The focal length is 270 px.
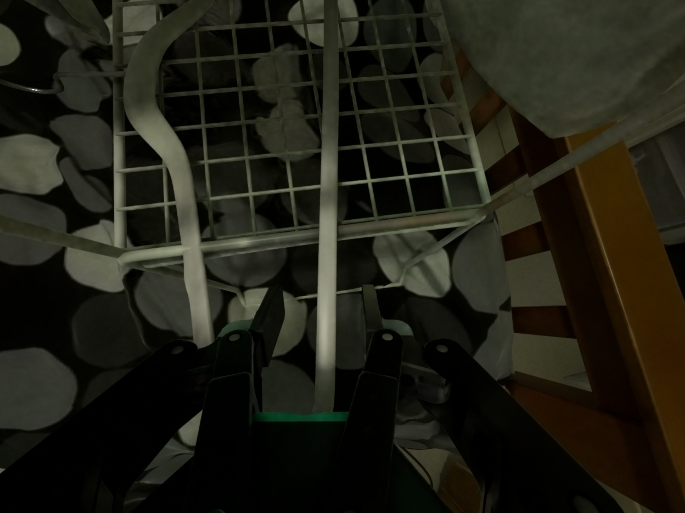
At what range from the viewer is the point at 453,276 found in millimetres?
319

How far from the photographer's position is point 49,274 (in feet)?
0.973

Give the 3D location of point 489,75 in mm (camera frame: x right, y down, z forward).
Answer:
(111, -137, 204)

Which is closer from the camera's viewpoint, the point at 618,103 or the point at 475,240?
the point at 618,103

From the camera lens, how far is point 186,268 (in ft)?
0.486

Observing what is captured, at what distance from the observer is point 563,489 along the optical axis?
0.187ft

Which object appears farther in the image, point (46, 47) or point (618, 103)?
point (46, 47)

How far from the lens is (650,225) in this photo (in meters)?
0.240

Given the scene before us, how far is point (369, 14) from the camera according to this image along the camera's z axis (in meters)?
0.392

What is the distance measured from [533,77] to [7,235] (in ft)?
1.674

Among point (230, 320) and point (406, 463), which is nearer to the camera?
point (406, 463)

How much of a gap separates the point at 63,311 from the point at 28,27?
0.363 meters

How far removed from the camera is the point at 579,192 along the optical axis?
0.242 meters

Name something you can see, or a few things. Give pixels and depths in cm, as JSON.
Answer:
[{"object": "wire shelf", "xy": [610, 136], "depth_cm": 9.4}, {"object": "white wire rack", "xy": [226, 243], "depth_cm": 15.3}, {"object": "white clothes hanger", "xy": [140, 95], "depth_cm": 17.6}]

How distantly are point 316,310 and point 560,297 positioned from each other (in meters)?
1.390

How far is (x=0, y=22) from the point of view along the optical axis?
339 mm

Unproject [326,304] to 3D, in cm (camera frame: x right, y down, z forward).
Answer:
(-0.8, 2.6, 14.4)

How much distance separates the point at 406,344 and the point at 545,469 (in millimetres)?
51
